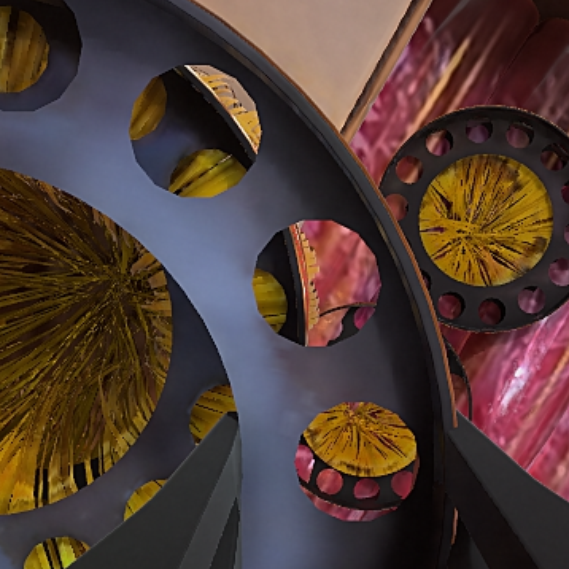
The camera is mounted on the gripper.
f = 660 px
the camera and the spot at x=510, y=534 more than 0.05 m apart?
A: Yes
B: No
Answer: A: Yes
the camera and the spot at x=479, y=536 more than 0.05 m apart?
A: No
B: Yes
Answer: B: Yes
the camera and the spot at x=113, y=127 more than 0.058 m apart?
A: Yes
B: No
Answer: A: Yes
